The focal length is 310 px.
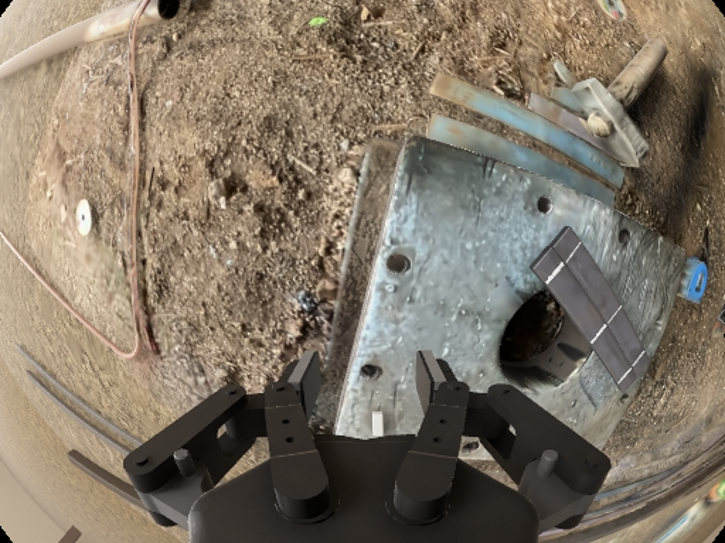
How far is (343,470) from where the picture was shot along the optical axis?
67 millimetres

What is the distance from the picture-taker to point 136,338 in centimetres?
34.3

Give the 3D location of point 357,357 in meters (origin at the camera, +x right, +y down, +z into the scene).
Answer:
(-0.004, 0.072, 0.251)

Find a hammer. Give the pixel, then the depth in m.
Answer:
[625,140], 0.219 m

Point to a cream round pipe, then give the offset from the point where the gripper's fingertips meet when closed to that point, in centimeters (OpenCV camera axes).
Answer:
[126,21], offset (-32.7, -39.4, 7.6)

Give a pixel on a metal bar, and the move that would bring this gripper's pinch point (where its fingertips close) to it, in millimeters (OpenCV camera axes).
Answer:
[594, 327], offset (211, 1, 73)

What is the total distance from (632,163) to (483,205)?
0.22 m

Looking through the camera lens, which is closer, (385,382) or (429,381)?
(429,381)

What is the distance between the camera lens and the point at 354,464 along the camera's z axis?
0.07m

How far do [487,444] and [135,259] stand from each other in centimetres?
42.1

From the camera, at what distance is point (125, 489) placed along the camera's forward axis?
459mm

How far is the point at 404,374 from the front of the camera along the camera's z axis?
25.2cm

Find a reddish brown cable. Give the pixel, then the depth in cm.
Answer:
(135, 166), 28.6 cm

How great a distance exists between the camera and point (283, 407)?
0.286ft

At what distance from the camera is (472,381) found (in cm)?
25.0

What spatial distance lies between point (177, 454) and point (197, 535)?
29mm

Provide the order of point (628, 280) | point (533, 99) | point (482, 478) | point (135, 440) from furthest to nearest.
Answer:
point (135, 440) > point (533, 99) > point (628, 280) > point (482, 478)

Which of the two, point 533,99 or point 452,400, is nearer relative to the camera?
point 452,400

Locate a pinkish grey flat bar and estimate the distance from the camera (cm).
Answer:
(564,122), 25.0 cm

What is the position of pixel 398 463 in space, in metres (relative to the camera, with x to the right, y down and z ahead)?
(0.010, 0.051, 0.070)

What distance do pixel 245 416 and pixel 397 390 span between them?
181 mm

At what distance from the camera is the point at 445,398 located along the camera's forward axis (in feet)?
0.33
